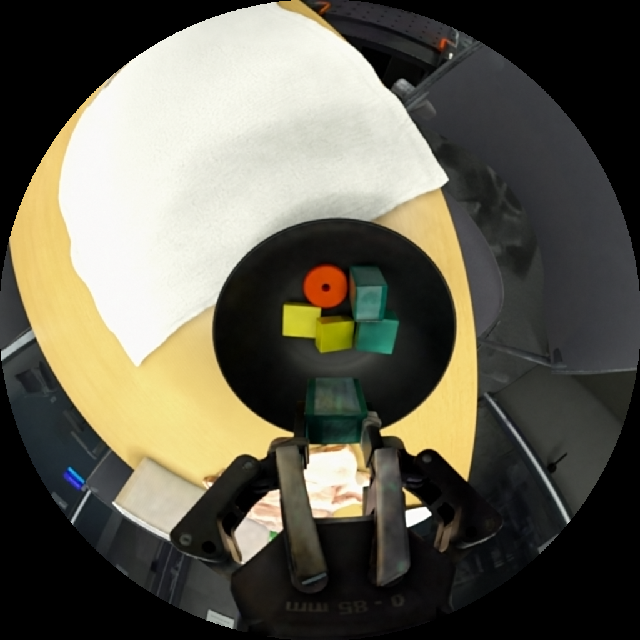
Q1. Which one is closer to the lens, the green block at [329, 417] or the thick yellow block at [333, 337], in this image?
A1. the green block

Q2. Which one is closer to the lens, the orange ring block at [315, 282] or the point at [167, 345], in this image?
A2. the orange ring block at [315, 282]

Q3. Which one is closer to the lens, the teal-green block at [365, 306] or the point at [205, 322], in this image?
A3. the teal-green block at [365, 306]

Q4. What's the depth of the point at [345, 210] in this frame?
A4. 16.3 centimeters

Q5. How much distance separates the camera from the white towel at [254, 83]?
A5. 11.3 centimeters

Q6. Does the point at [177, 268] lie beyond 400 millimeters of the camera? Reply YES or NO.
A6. NO

